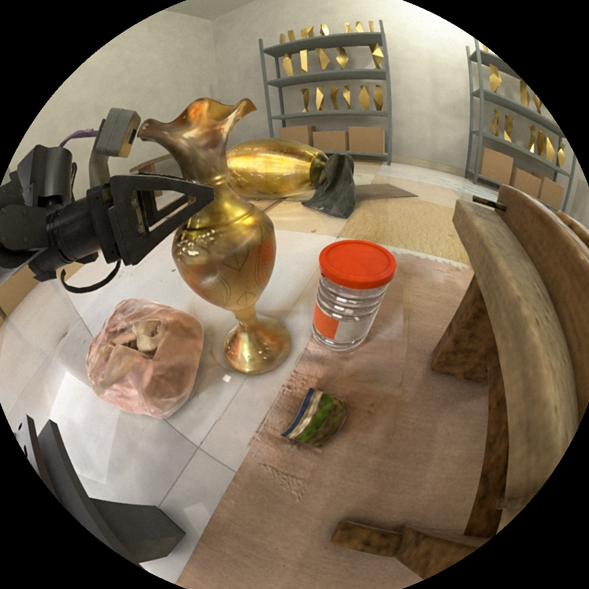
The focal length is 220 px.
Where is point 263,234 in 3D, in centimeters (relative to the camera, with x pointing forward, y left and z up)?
(19.7, 2.9, 5.6)

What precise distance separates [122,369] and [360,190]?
3.884 feet

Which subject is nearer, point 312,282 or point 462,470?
point 462,470

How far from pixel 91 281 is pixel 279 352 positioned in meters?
0.876

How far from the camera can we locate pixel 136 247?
0.124 m

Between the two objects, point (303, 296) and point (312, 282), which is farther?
point (312, 282)

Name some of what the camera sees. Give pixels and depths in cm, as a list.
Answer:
- dark grey cloth (336, 179): 76.0 cm
- pink plastic bag (164, 354): 24.4 cm
- large brass vessel (284, 164): 74.6 cm
- brass vase (234, 237): 17.9 cm

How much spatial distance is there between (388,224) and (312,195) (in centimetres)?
46.3

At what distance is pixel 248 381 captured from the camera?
0.300m

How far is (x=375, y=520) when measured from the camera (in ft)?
0.438

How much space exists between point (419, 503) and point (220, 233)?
36.6 centimetres

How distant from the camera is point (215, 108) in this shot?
0.109m

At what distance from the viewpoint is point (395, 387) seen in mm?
264

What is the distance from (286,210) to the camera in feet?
2.722

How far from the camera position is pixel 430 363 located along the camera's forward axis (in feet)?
0.923

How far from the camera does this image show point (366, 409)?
9.76 inches

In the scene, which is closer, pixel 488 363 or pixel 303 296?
pixel 488 363

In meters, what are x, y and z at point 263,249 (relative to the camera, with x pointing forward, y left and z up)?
(0.201, 0.029, 0.042)
